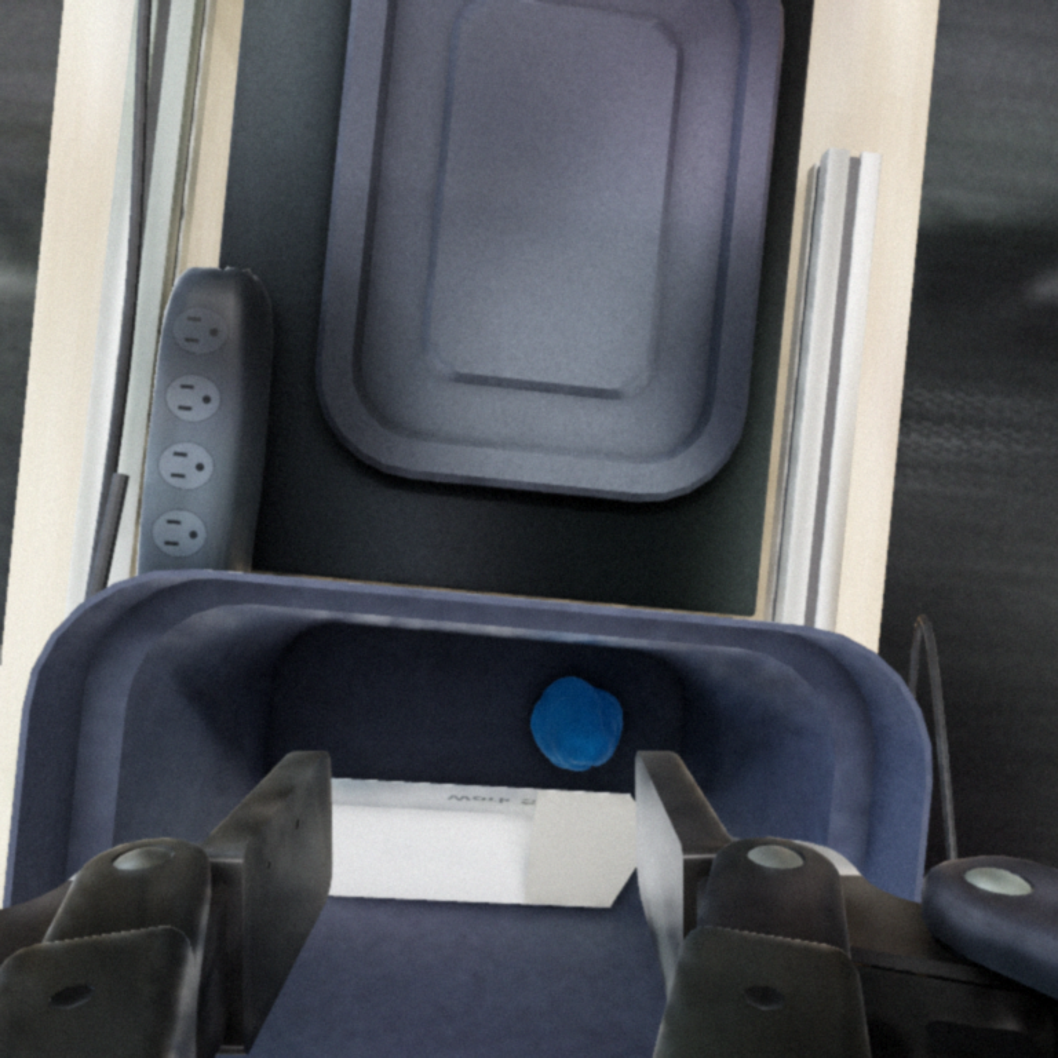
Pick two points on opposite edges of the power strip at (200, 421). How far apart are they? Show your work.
Real span: about 7.4 cm
Endpoints: (150, 417), (266, 428)
Apparent span = sqrt((266 - 150)^2 + (428 - 417)^2) = 117 px
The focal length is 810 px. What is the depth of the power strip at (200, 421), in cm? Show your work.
Distance from the camera = focal length * real span / apparent span = 810 * 7.4 / 117 = 51.2 cm
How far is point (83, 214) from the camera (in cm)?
54.9
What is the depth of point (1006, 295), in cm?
135.9
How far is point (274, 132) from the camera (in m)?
0.54
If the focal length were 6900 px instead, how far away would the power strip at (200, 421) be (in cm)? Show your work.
Distance from the camera = focal length * real span / apparent span = 6900 * 7.4 / 117 = 436.4 cm
